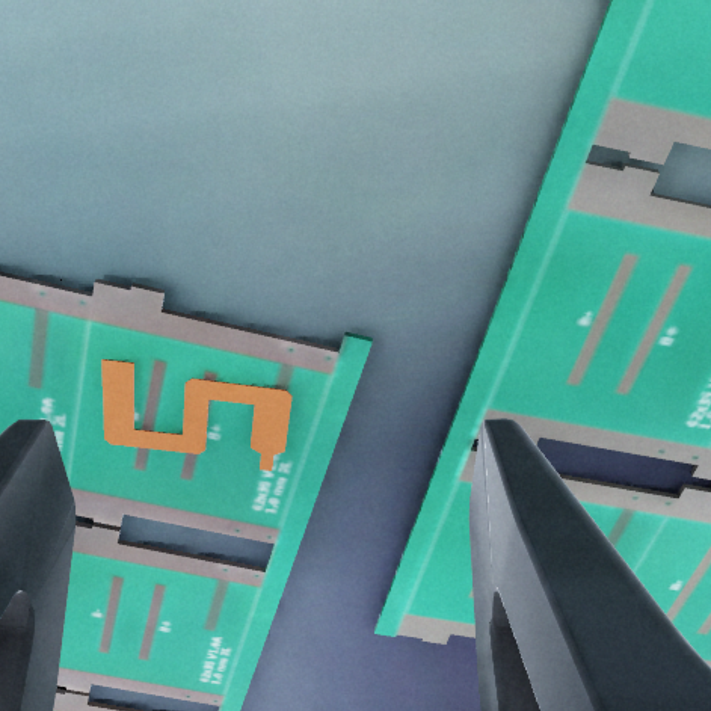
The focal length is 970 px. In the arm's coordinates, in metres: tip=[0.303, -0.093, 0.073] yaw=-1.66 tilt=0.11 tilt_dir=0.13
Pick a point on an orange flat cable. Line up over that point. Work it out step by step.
Orange flat cable: at (266, 427)
Going straight down, the gripper lands at: (297, 219)
Gap right in the image ≈ -0.006 m
Gap up in the image ≈ -0.035 m
Image right, in the arm's axes = (cos(yaw), sin(yaw)) = (cos(-1.66), sin(-1.66)) = (-0.089, -0.996)
Image up, in the arm's axes = (-sin(yaw), cos(yaw)) = (0.996, -0.089)
Move = gap right · image right + gap up · image up = -0.006 · (-0.089, -0.996) + (-0.035) · (0.996, -0.089) = (-0.034, 0.009) m
New position = tip + move = (0.303, -0.093) + (-0.034, 0.009) = (0.269, -0.084) m
Distance to move = √((-0.034)² + 0.009²) = 0.035 m
Already lined up (within 0.02 m)? 0.035 ≥ 0.02, so no
